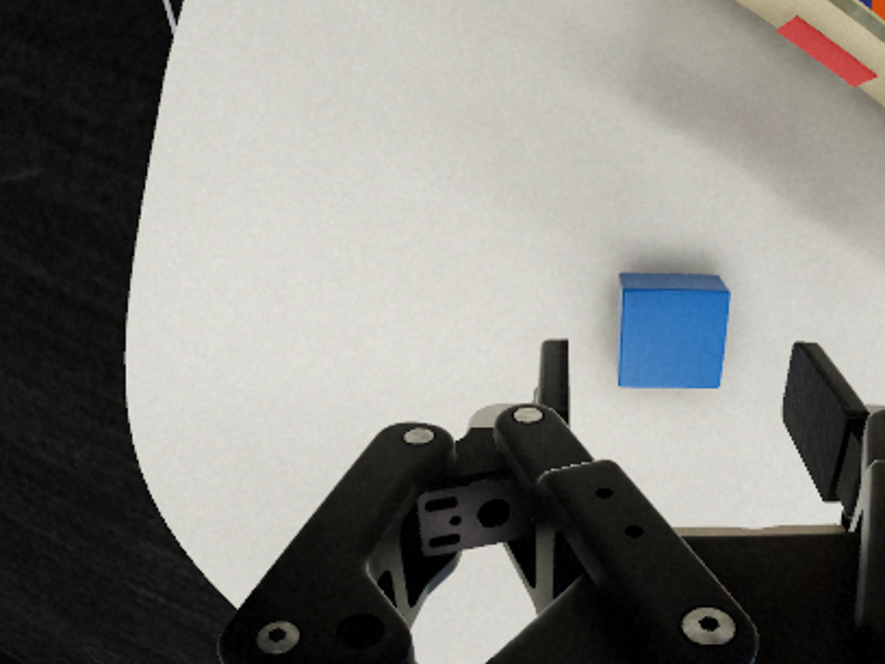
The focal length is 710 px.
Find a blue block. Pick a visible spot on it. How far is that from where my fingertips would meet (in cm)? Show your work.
Where the fingertips would meet: at (677, 369), depth ≈ 16.9 cm
Blue block: at (656, 311), depth ≈ 18.3 cm
Ahead = object depth − fingertip depth = 18.3 − 16.9 = 1.4 cm
Right of the fingertips ≈ -0.3 cm
Down from the fingertips ≈ -1.5 cm
Straight-line distance = √(ahead² + right² + down²) = √(1.4² + (-0.3)² + (-1.5)²) = 2.1 cm
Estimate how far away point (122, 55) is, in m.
0.85
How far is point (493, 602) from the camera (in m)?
0.25
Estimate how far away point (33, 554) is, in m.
1.33
